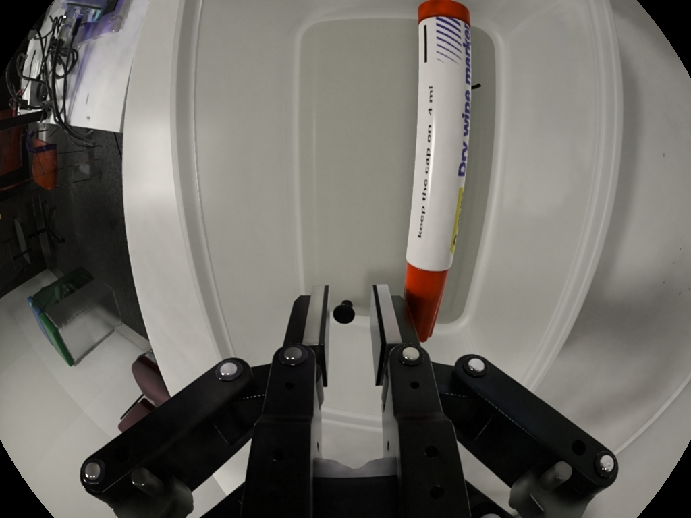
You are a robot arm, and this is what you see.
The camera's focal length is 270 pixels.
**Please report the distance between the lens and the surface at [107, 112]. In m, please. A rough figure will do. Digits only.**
0.26

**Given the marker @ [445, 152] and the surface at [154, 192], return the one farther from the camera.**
surface at [154, 192]

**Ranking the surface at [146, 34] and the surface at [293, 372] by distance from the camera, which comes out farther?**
surface at [146, 34]

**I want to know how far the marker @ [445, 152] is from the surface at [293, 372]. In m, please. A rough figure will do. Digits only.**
0.08

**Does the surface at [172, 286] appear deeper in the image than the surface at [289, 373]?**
Yes

